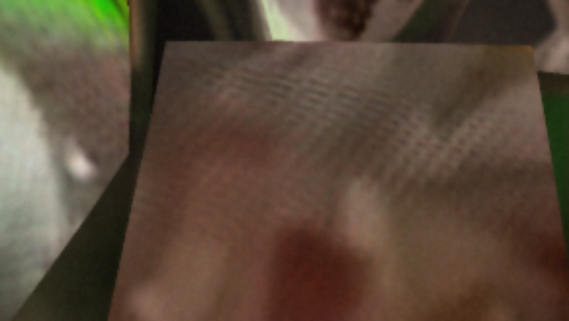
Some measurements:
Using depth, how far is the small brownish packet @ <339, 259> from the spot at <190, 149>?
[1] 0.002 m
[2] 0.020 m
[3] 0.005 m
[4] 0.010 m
[2]
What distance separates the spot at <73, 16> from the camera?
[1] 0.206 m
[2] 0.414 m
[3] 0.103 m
[3]
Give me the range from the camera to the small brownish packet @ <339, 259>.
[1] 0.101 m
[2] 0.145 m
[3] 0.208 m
[1]
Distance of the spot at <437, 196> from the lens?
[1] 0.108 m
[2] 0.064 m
[1]
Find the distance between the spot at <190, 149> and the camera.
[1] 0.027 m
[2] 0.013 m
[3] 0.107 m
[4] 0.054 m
[3]
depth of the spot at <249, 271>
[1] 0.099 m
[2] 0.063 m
[1]
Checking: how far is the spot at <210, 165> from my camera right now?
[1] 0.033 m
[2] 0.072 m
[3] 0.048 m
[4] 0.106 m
[4]
